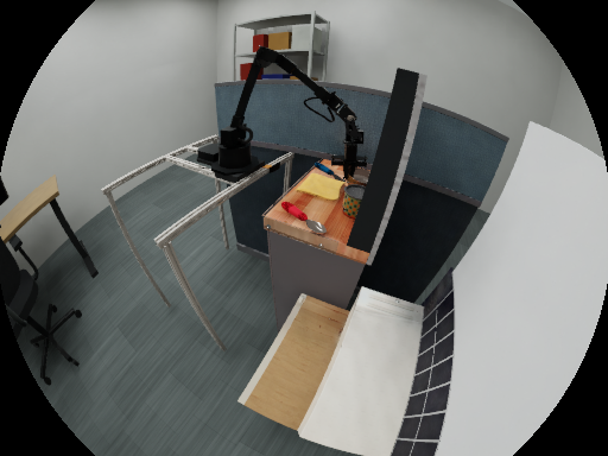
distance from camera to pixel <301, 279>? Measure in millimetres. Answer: 584 mm
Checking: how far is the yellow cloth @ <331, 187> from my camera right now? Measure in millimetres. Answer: 594 mm
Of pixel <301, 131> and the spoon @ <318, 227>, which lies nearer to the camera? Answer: the spoon @ <318, 227>
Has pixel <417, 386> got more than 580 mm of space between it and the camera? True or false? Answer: false
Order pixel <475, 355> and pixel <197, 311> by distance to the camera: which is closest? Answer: pixel <475, 355>
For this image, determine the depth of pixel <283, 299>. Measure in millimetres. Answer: 705 mm
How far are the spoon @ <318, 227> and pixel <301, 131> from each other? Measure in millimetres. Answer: 467 mm
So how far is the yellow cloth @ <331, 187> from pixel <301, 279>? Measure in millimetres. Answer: 276 mm
